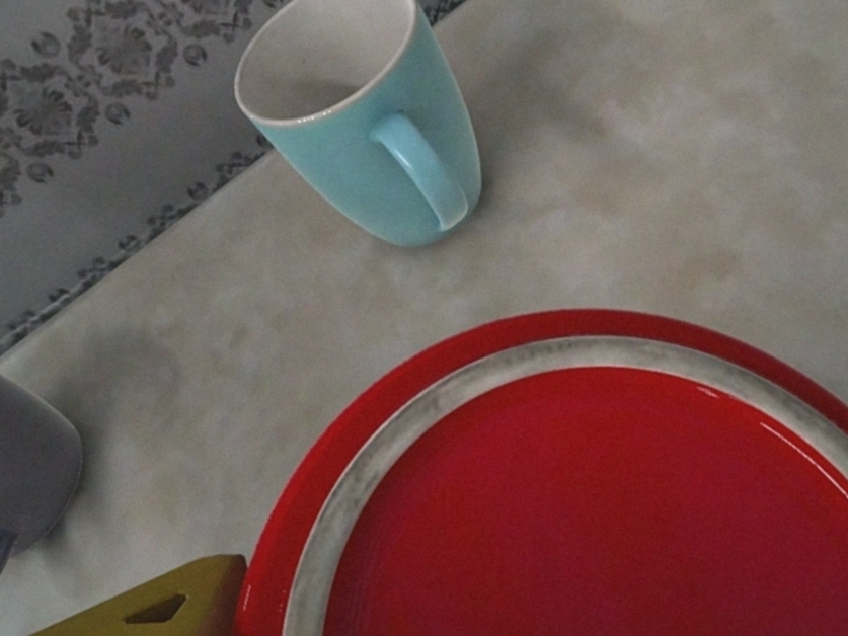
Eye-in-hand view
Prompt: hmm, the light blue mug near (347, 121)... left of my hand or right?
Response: Left.

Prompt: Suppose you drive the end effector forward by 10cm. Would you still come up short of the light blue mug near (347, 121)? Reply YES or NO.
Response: YES.

